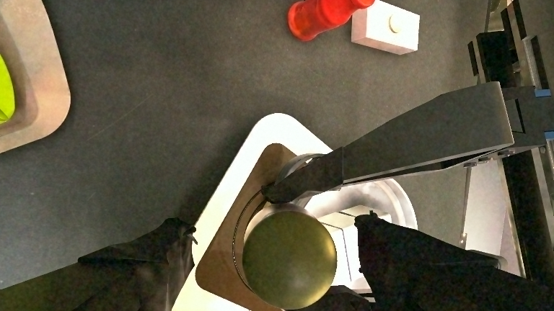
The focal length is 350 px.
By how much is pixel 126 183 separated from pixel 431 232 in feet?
1.099

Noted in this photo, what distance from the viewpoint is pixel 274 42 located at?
0.291 m

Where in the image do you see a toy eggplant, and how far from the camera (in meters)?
(287, 248), 0.081 meters

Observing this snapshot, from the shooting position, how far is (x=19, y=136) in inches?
7.71

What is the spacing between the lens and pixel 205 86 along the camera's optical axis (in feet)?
0.862

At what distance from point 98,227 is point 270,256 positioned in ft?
0.619

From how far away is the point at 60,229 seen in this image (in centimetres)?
21.9

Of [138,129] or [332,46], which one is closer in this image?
[138,129]

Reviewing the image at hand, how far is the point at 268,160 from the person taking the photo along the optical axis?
9.94 inches

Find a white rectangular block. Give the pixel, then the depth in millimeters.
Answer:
(389, 19), 327 millimeters

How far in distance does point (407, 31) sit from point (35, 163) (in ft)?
1.066

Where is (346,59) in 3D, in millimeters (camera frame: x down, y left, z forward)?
(-90, -65, 332)

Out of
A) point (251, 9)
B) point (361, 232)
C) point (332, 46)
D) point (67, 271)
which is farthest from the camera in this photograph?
point (332, 46)

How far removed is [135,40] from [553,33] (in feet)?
0.735

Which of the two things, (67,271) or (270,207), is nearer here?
(67,271)

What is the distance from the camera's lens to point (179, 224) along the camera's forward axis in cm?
9.6

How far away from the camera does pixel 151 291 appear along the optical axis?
0.074 m

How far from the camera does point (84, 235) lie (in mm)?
225

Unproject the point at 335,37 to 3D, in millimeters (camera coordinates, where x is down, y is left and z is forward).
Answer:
(-108, -53, 324)
